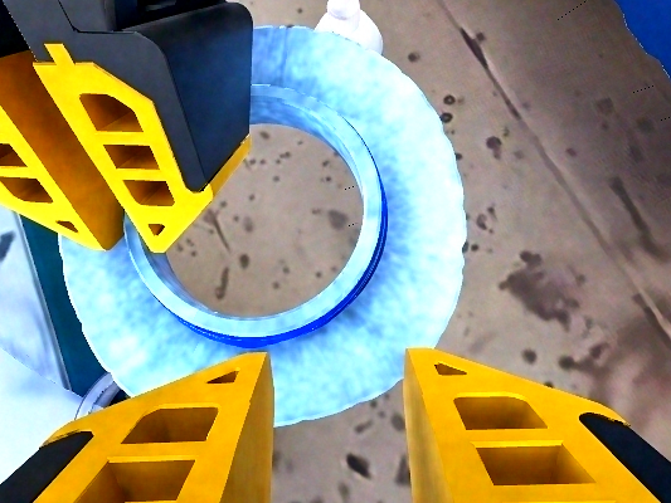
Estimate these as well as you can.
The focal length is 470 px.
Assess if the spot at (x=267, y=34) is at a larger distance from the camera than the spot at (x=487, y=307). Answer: no
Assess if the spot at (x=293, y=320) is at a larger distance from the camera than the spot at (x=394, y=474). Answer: no
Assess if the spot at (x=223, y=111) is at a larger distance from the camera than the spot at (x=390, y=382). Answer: no
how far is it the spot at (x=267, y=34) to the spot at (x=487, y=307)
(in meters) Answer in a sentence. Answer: As the crow flies, the spot at (x=267, y=34) to the spot at (x=487, y=307) is 0.194 m.
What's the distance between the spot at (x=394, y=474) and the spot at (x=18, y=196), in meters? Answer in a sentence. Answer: In the real scene, the spot at (x=394, y=474) and the spot at (x=18, y=196) are separated by 0.224 m, point to point.
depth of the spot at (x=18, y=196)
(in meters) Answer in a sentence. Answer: From the viewpoint of this photo, the spot at (x=18, y=196) is 0.123 m away.
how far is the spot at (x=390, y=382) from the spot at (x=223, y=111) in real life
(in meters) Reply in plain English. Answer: Straight-line distance, the spot at (x=223, y=111) to the spot at (x=390, y=382): 0.091 m.
